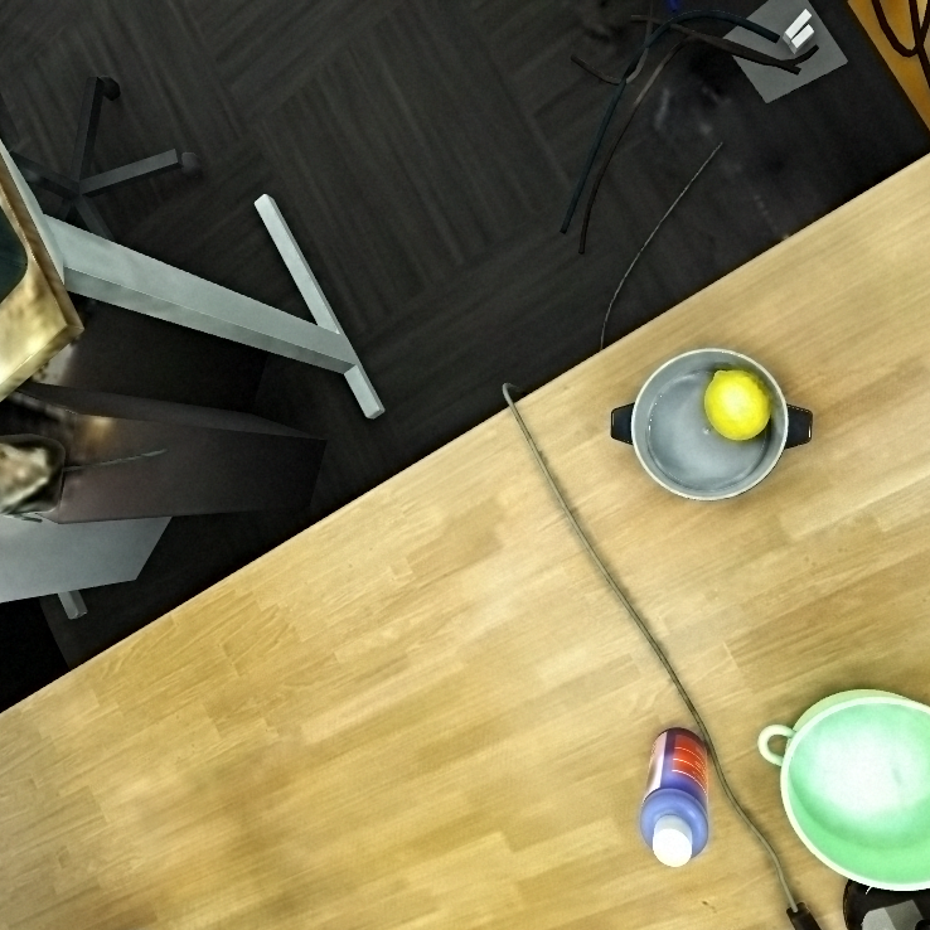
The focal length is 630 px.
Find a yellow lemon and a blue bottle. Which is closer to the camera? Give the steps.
Yellow lemon: pixel (750, 407), depth: about 51.3 cm
Blue bottle: pixel (676, 793), depth: about 46.2 cm
Comparison: 46.2 < 51.3
Closer to the camera: blue bottle
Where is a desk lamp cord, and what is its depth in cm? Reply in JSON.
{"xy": [571, 519], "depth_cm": 59.6}
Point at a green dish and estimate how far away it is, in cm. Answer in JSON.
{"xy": [912, 770], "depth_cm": 53.5}
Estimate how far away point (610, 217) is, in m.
1.341
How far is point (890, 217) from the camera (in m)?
0.528
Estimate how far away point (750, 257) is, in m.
1.267
